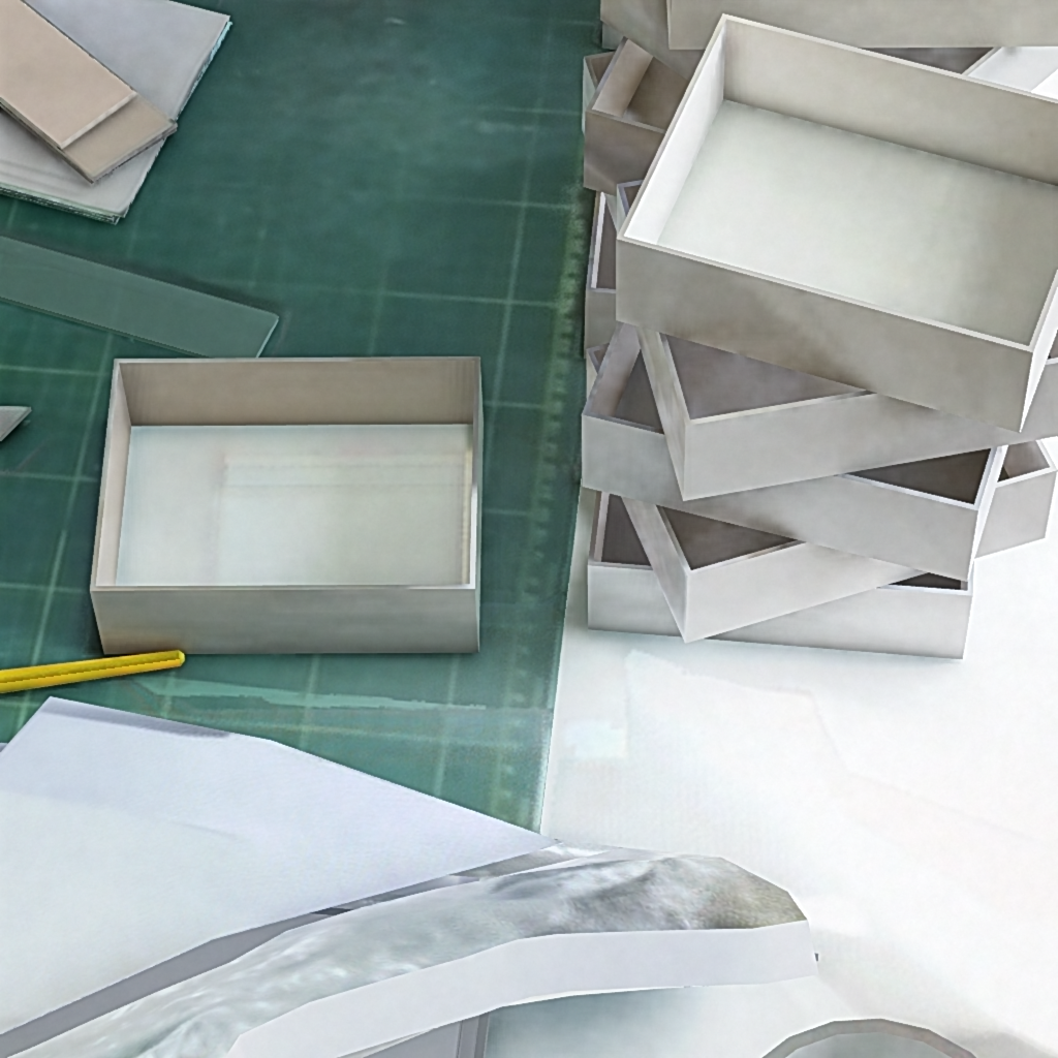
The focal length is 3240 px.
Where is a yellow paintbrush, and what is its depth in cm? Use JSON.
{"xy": [137, 664], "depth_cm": 114.6}
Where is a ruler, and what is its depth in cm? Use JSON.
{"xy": [200, 313], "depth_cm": 124.4}
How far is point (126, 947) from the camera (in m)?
0.997
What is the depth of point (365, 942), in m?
0.982
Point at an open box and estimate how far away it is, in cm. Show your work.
Location: (329, 547)
Opposite edges: (99, 505), (481, 505)
Apparent size = 481 − 99 = 382 px
Real size ≈ 13.9 cm
Distance = focal length × real size / apparent size = 3240 × 13.9 / 382 = 117.9 cm
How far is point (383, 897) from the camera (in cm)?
106.2
